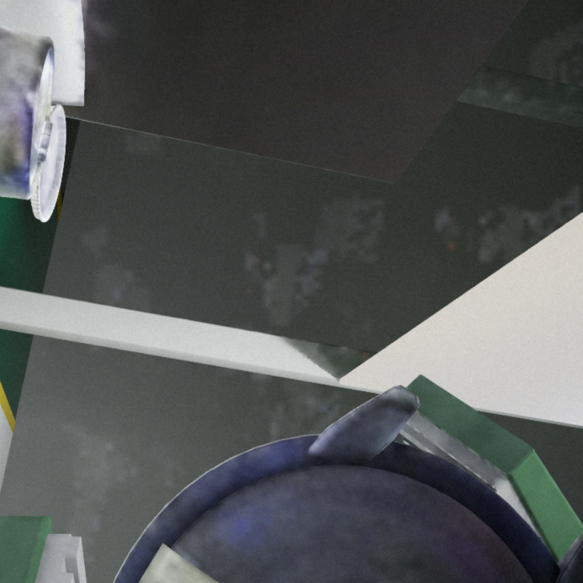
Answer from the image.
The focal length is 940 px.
nearer to lens (the point at (439, 568) / the point at (457, 29)):
point at (439, 568)
more distant: the point at (193, 505) or the point at (136, 117):
point at (136, 117)
estimated 3D distance, the point at (457, 29) to the point at (439, 568) (inches):
13.7
the point at (244, 362) depth estimate (inches):
41.9
distant one of the point at (196, 26), the point at (230, 519):
point at (196, 26)
measured distance the point at (196, 26) to the point at (136, 117) (inches):
3.6
